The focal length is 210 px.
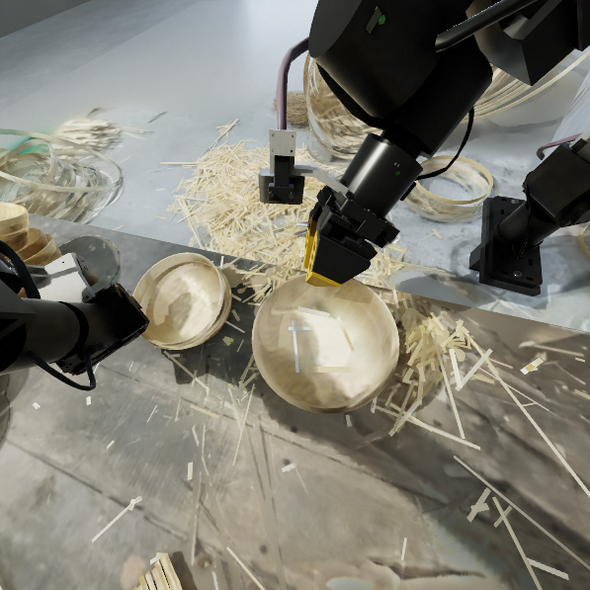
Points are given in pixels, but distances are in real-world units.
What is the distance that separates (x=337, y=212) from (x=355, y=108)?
7.6 cm

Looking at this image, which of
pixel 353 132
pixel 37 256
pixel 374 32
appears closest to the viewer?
pixel 374 32

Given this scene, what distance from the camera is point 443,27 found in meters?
0.116

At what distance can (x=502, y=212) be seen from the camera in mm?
413

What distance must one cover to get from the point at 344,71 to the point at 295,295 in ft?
0.688

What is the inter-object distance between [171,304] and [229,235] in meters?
0.255

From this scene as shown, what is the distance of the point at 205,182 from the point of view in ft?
2.151

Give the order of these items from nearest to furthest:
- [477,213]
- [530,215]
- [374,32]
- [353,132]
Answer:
[374,32] → [530,215] → [477,213] → [353,132]

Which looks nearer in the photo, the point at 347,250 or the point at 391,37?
the point at 391,37

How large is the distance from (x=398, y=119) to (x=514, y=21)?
6.0 centimetres

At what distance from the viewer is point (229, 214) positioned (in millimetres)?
561

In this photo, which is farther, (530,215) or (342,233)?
(530,215)

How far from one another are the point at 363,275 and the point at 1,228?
638 millimetres

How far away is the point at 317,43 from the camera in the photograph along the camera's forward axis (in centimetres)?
12.3

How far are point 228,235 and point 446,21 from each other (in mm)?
498

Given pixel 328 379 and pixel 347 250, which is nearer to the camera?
pixel 347 250

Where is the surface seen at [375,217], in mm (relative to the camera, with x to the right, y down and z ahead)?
(64, -62, 168)

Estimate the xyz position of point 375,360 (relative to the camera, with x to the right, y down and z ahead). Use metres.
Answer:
(0.092, 0.075, 0.240)

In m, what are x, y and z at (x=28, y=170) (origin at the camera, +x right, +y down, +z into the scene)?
(-0.945, -0.442, 0.716)

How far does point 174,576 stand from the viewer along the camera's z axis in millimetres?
219

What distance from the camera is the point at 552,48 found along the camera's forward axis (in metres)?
0.119

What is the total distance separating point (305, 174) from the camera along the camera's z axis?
172 millimetres

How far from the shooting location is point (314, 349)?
0.823 feet
